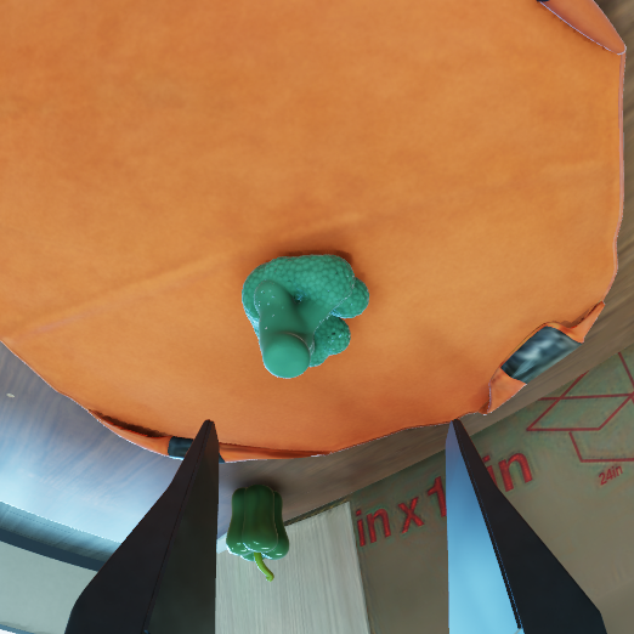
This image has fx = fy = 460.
**tcp to the green broccoli along the approach axis, how far
(in cm) Reply in plain English.**
3.5 centimeters ahead.

**What lateral correction lines the TCP up with the green bell pepper, in cm? Reply in plain English.**
5.3 centimeters to the left, roughly.

**Do we move right or left to line up with the surface at column 55, row 180? Reply in plain English.**
Left, as far as I can tell.

